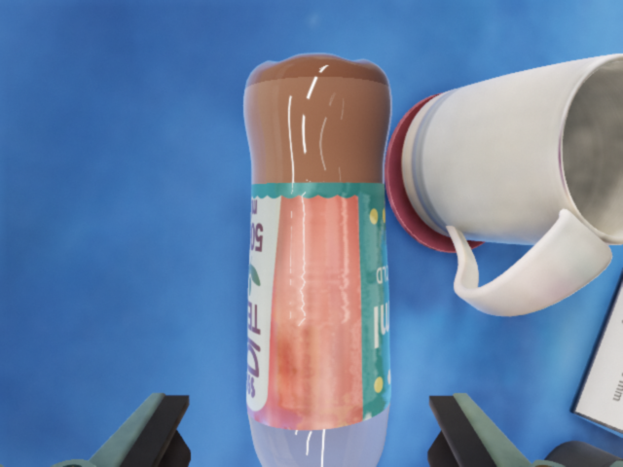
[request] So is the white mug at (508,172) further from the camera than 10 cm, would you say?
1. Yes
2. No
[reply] 1. Yes
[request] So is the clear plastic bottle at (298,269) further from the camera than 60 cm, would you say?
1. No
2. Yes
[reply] 1. No
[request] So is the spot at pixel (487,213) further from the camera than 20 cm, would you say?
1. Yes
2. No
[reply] 1. Yes
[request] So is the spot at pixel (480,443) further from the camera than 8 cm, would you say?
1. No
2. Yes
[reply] 2. Yes
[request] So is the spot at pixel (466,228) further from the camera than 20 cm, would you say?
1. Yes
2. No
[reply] 1. Yes
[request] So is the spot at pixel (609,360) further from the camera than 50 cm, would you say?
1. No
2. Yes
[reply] 1. No
